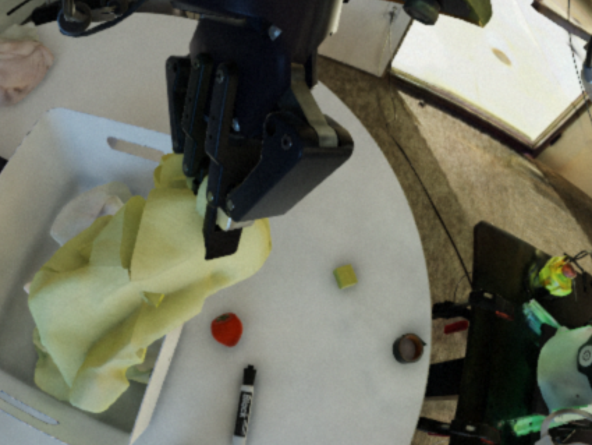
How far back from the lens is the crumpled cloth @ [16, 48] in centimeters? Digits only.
59.1
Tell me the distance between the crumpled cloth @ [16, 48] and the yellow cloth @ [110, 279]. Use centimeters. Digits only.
81.6
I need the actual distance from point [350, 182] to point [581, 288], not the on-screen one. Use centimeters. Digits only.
65.2
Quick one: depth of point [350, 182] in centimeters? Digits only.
67.5
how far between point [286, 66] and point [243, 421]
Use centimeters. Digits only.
44.8
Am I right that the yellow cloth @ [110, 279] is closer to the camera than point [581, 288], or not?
Yes.
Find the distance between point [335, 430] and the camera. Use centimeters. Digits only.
46.8
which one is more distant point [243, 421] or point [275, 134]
point [243, 421]
